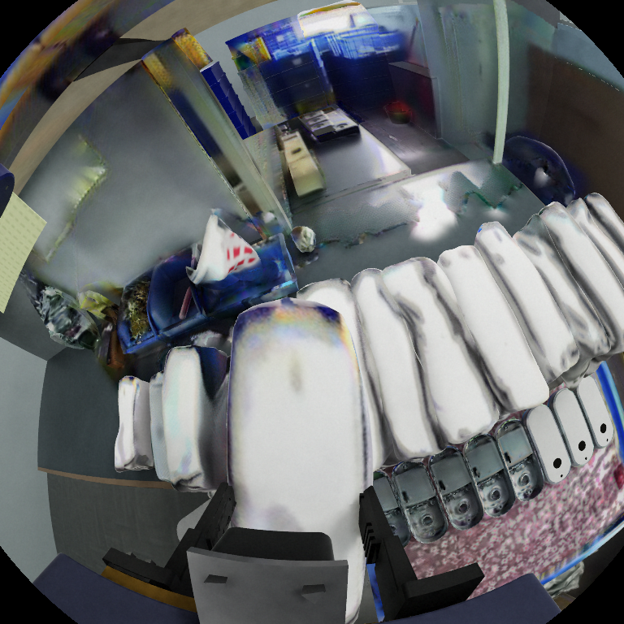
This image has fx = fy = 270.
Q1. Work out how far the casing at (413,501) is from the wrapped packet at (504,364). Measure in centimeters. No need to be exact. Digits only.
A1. 34

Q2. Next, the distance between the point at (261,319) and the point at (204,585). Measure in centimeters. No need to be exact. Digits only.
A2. 10

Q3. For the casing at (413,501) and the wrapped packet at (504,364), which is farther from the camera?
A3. casing

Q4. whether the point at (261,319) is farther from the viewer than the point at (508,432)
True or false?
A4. False

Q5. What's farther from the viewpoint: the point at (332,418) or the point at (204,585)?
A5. point at (332,418)

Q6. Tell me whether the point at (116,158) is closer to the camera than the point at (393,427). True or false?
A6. False

